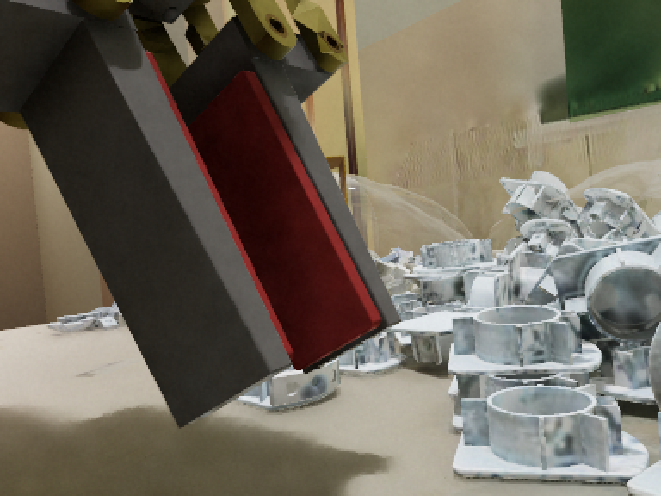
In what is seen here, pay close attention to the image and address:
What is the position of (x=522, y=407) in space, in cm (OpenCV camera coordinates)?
(4.9, 4.1, 15.9)

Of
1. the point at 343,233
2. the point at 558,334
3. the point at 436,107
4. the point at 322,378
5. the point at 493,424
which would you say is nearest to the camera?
the point at 343,233

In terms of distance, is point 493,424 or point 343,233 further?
point 493,424

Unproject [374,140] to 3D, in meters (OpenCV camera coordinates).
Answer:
(0.069, -0.169, 0.978)

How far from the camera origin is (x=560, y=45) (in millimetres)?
676

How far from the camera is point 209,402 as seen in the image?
0.303 ft

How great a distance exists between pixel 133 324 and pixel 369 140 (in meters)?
0.91

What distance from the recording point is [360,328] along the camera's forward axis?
0.11 metres

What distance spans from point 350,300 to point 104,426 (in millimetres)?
132

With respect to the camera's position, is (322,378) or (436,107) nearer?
(322,378)

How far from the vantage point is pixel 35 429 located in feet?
0.68

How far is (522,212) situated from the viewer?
0.35 metres

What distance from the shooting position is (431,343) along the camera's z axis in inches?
9.37

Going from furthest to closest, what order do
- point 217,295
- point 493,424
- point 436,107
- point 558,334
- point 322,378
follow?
point 436,107 > point 322,378 > point 558,334 > point 493,424 > point 217,295

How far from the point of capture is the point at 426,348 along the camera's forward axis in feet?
0.79

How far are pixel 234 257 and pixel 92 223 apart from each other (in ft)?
0.09

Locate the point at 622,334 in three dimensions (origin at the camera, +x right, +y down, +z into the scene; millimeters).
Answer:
(87, 26, 184)

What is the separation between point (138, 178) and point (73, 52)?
2.3 centimetres

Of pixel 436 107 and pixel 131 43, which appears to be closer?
pixel 131 43

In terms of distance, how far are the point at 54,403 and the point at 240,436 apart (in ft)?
0.32

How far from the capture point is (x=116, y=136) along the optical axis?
94mm

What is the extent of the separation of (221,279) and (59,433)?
0.482 feet

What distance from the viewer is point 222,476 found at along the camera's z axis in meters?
0.15
